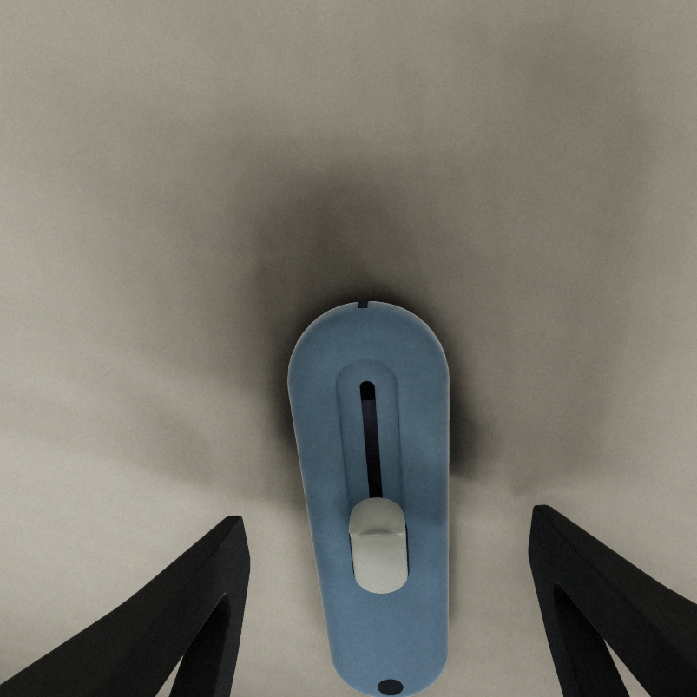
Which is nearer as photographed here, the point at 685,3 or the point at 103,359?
the point at 685,3

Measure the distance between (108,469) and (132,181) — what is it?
0.07 meters

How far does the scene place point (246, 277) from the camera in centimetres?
9.8

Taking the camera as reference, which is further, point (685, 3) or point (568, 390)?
point (568, 390)

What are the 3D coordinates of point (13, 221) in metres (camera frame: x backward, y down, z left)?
(-0.096, -0.023, 0.061)

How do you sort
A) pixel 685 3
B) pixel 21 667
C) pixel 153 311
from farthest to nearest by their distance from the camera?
pixel 21 667 → pixel 153 311 → pixel 685 3

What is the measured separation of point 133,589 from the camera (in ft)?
0.44

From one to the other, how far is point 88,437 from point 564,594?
10.4 cm

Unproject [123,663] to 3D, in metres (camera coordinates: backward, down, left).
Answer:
(-0.059, 0.036, 0.026)

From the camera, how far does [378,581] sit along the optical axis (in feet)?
0.35

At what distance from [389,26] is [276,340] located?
0.190ft

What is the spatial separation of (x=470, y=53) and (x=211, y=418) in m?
0.09

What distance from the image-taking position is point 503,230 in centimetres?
9.1

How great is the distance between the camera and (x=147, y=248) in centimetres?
9.7

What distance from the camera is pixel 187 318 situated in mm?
102

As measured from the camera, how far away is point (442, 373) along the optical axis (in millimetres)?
91

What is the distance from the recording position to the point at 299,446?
3.91 inches
